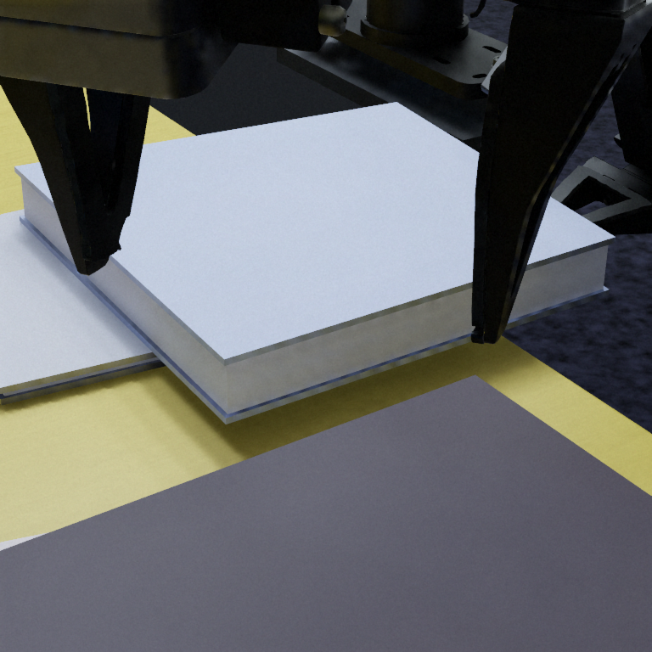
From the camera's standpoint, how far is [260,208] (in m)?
0.692

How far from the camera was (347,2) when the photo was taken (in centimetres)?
24.0

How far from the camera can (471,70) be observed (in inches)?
34.98

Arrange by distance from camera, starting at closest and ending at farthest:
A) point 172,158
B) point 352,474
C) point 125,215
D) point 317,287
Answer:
point 125,215, point 352,474, point 317,287, point 172,158

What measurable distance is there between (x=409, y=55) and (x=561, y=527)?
0.500m

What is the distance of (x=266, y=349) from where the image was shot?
1.900 feet

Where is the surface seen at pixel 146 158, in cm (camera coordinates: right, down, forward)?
(-9.1, -8.5, 74.3)

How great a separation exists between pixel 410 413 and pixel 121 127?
0.208 m

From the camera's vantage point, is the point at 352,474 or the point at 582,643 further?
the point at 352,474

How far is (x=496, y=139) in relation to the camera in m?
0.288

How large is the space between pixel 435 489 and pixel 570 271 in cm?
20.8

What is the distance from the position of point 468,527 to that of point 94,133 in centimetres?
18.9

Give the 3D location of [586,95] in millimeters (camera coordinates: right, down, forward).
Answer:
(49, -43, 276)

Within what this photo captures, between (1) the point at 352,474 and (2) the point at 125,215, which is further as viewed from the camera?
(1) the point at 352,474

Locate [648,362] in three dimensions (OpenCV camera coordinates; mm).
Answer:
(463, 52, 2112)

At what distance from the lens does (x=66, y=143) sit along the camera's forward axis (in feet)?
1.058

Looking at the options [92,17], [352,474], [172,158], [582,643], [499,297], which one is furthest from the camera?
[172,158]

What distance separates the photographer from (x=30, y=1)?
234 mm

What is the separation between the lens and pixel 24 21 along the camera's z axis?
23.8 centimetres

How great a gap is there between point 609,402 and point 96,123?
1728mm

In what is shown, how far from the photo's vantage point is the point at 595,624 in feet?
1.404

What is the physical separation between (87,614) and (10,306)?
26.6 centimetres

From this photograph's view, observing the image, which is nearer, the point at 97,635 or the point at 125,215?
the point at 125,215
